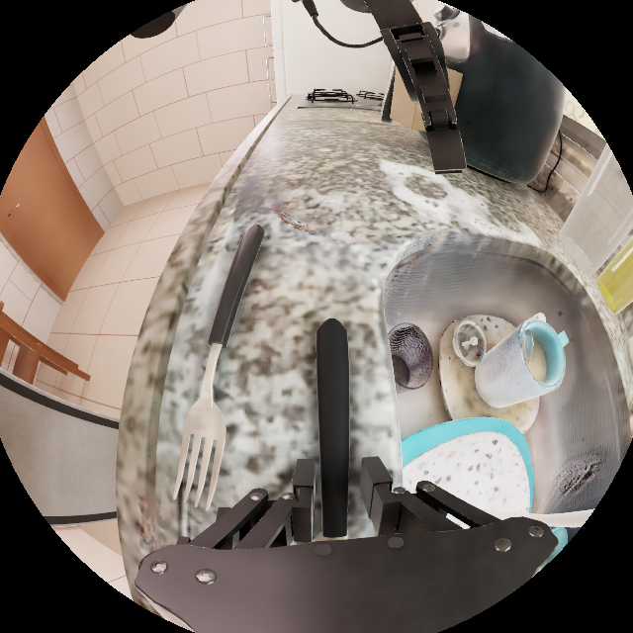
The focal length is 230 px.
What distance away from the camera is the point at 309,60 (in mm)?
724

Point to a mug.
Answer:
[497,381]

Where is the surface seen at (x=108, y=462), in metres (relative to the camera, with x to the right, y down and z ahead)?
(-0.393, 0.275, 0.251)

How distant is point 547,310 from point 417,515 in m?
0.35

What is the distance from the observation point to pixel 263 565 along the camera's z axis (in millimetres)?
26

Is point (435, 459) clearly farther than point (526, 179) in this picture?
No

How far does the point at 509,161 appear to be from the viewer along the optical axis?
215mm

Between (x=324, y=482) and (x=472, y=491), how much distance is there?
0.695ft

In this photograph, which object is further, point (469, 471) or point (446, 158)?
point (469, 471)

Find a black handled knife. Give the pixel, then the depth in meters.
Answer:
(333, 361), 0.110 meters

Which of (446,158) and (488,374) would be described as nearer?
(446,158)

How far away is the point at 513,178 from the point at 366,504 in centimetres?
47.1

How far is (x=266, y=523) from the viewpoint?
44mm

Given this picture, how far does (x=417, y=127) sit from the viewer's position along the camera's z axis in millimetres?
235

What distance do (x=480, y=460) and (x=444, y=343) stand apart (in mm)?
151

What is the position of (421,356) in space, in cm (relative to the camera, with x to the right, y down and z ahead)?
(11.2, 4.2, 22.8)

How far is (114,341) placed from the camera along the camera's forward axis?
3.531 ft

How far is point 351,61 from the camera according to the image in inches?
28.50

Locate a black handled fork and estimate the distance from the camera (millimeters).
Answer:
(211,423), 98 millimeters

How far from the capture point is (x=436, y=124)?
74 millimetres
